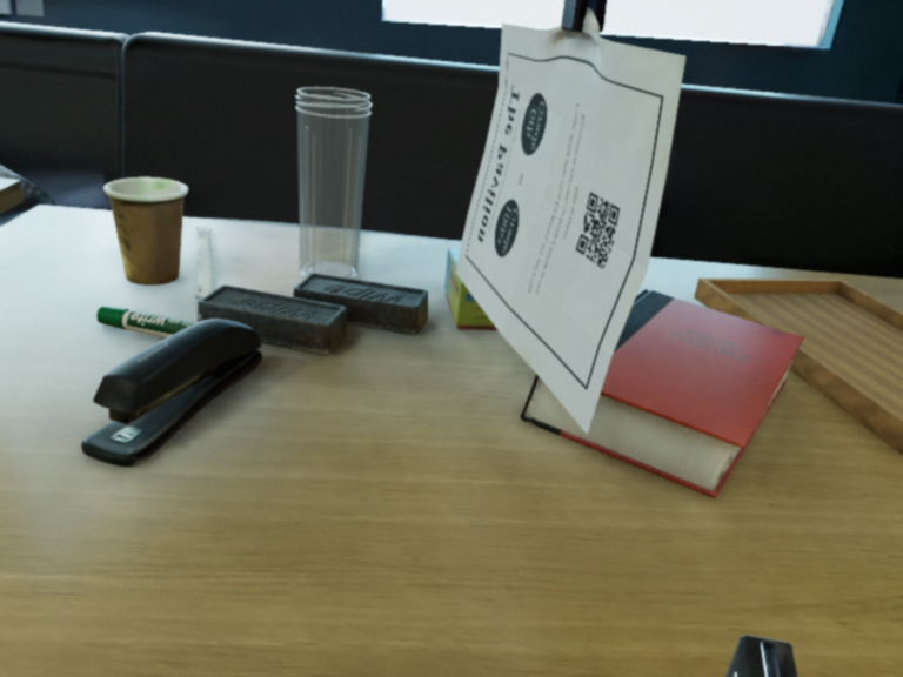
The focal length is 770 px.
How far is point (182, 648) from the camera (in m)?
0.38
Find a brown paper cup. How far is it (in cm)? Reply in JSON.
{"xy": [140, 214], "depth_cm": 75.0}
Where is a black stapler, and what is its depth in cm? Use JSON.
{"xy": [180, 374], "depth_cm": 54.9}
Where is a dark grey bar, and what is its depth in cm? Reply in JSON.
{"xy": [390, 306], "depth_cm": 73.2}
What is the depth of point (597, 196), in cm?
47.2
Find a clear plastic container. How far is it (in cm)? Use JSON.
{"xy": [319, 145], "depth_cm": 77.5}
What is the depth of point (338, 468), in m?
0.53
